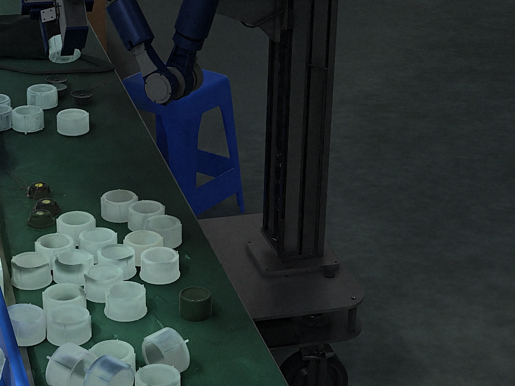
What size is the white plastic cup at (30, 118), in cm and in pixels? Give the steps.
True size ≈ 6.6 cm
Opposite edges: (12, 120), (43, 118)
Size in pixels = sqrt((43 - 12)^2 + (120 - 118)^2) = 31 px
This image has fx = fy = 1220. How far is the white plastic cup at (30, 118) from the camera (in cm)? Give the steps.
Depth = focal length * true size / size in pixels = 1220 * 6.6 / 31 = 259.7 cm
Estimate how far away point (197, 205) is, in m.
3.801
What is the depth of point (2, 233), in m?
2.145
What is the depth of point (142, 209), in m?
2.205
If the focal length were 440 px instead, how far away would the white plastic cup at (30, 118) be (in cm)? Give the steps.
Depth = focal length * true size / size in pixels = 440 * 6.6 / 31 = 93.7 cm
